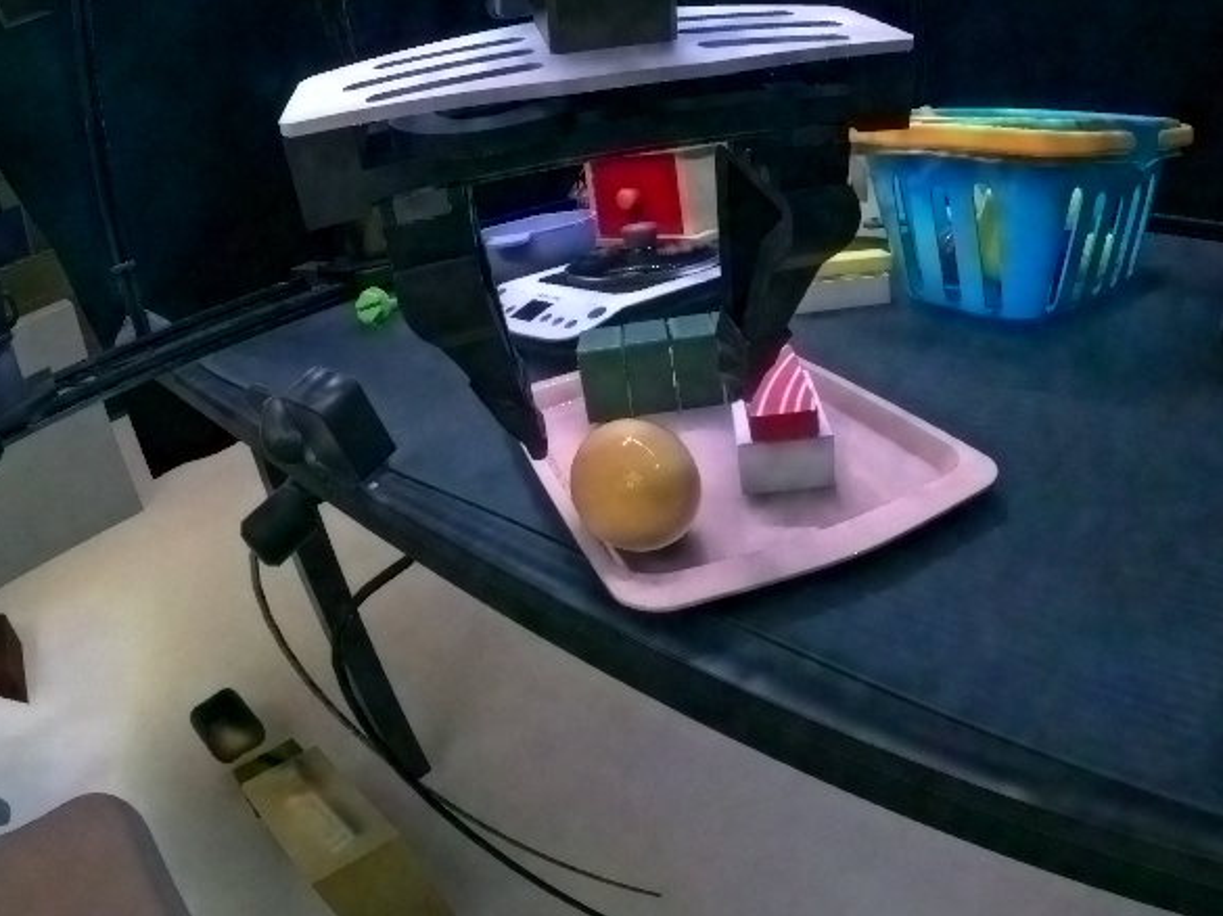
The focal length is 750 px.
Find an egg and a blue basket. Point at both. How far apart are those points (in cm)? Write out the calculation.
Egg: at (661, 486), depth ~ 22.7 cm
Blue basket: at (1017, 151), depth ~ 35.5 cm
Difference across the image ~ 23.8 cm
Depth difference = 35.5 - 22.7 = 12.8 cm
Straight-line distance = sqrt(difference across the image**2 + depth difference**2) = sqrt(23.8**2 + 12.8**2) = 27.0 cm
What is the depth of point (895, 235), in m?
0.480
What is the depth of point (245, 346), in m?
0.628
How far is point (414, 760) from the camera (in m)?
1.043
